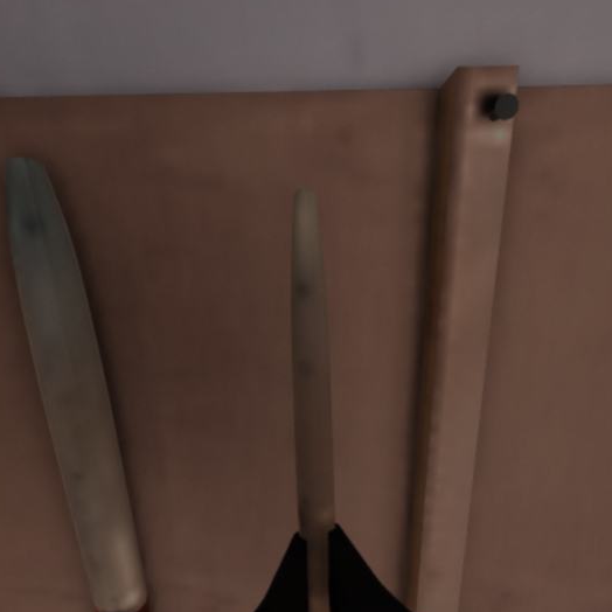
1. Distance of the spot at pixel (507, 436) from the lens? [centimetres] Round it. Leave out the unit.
16
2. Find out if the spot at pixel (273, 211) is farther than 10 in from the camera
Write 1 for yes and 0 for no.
0
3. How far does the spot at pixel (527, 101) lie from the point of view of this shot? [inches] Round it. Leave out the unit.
6
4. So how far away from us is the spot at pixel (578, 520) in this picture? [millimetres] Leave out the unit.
168
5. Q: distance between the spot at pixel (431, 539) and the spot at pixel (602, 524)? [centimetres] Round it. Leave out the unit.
9
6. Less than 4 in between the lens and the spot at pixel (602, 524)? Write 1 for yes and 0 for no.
0
